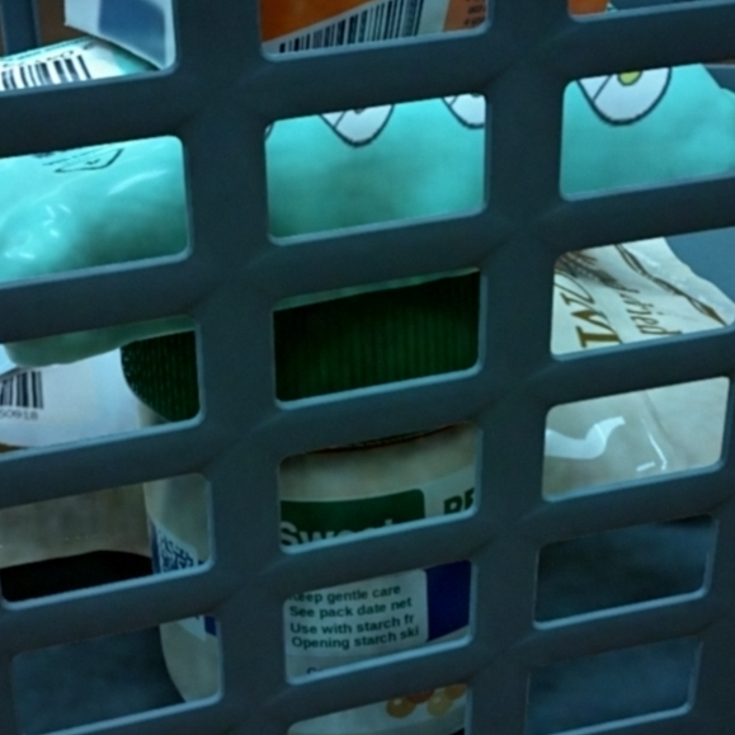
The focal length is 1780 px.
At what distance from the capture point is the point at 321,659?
0.274m

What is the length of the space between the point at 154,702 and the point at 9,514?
0.156 ft

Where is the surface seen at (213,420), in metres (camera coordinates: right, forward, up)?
(-0.018, 0.214, -0.006)

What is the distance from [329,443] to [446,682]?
0.047 metres

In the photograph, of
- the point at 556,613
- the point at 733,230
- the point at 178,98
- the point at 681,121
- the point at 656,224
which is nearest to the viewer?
the point at 178,98

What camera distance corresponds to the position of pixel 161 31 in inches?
9.63

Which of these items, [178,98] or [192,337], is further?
[192,337]

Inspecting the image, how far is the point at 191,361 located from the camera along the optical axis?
0.256m

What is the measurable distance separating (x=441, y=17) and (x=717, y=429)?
135 millimetres

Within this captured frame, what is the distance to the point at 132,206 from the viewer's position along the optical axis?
220mm

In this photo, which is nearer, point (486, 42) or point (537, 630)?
point (486, 42)

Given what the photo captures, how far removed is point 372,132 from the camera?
234 mm

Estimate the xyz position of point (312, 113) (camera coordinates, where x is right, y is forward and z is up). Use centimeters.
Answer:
(-0.6, 19.7, 2.8)

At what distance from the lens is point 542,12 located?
0.654ft

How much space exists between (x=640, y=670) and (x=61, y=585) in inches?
4.34

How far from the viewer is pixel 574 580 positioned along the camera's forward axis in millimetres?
333

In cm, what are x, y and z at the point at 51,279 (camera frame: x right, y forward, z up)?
(-3.5, 19.8, 1.0)

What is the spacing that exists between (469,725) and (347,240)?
0.275 ft

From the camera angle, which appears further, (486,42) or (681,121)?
(681,121)

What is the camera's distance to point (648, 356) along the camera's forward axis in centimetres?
22.8

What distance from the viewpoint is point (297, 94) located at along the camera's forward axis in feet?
0.642

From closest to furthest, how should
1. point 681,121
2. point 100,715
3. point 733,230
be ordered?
point 681,121
point 100,715
point 733,230
